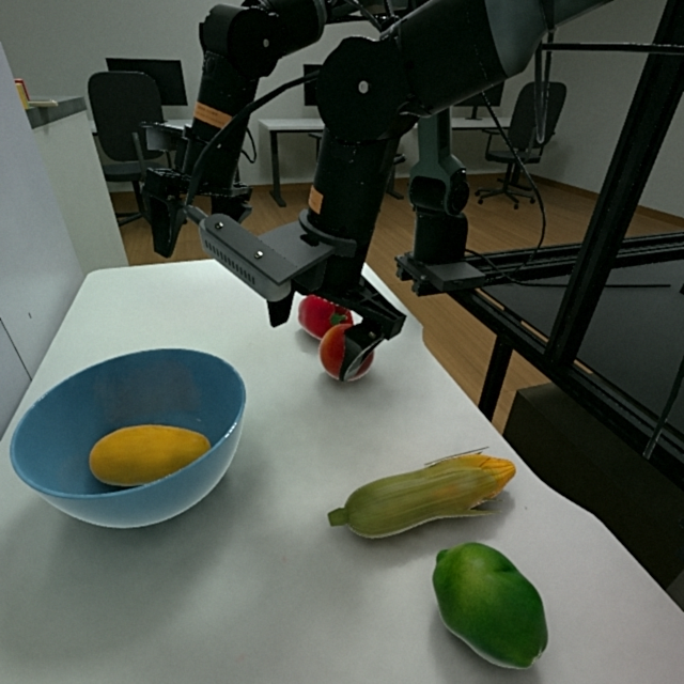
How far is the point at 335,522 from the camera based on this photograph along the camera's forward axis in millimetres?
367

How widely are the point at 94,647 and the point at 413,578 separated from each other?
25.4cm

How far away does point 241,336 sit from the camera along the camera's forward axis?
678 millimetres

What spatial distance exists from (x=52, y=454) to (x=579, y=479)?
84.8 cm

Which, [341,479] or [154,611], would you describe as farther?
[341,479]

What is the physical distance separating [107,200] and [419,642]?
1.616m

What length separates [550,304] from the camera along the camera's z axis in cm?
74.0

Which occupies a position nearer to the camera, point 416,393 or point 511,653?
point 511,653

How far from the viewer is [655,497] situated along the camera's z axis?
68.8cm

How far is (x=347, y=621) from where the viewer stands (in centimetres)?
32.6

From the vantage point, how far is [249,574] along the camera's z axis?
355 mm

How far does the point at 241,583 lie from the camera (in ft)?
1.145

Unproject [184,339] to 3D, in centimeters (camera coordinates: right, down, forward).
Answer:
(-25.8, -0.4, 66.7)

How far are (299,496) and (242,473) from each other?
0.232 ft

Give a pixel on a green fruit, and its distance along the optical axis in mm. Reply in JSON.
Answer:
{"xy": [481, 600], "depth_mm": 284}

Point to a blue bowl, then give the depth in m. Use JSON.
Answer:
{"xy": [196, 386], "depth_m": 0.477}

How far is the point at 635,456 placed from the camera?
0.762m

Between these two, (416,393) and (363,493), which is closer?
(363,493)

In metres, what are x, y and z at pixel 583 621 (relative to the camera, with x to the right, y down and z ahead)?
(0.194, 0.226, 0.329)

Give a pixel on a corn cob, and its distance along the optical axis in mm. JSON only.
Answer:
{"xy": [472, 485], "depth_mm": 385}
